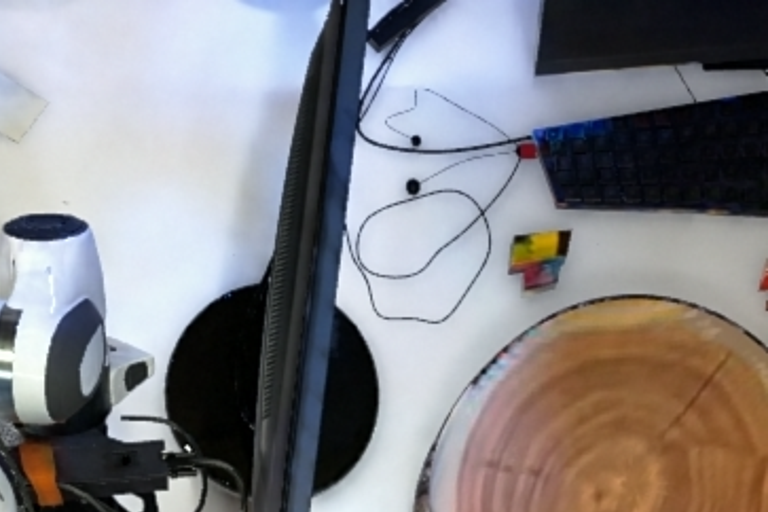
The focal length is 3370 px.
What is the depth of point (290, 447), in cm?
255.2
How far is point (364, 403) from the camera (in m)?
3.000
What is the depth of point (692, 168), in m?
3.065
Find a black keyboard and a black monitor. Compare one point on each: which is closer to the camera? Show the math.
Black keyboard: pixel (675, 157), depth: about 307.3 cm
Black monitor: pixel (312, 371), depth: about 257.1 cm
Comparison: 257.1 < 307.3
Answer: black monitor
